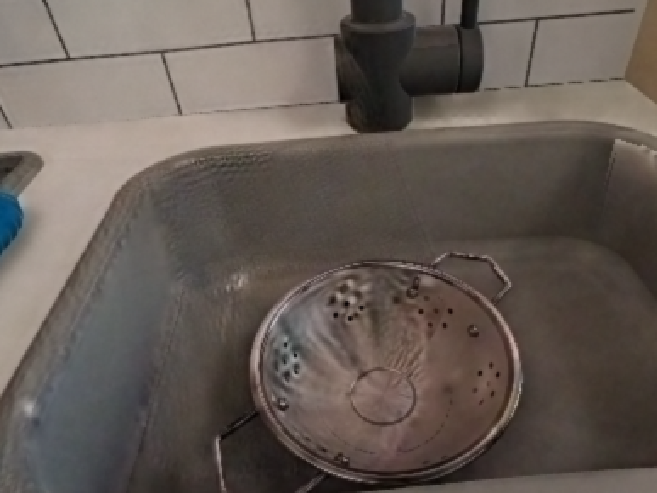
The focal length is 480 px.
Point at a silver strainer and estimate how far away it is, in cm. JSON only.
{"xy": [379, 398], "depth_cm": 20.0}
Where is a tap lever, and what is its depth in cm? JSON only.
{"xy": [464, 31], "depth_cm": 22.0}
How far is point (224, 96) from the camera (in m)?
0.272
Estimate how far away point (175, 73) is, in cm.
26.3
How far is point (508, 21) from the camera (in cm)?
25.1
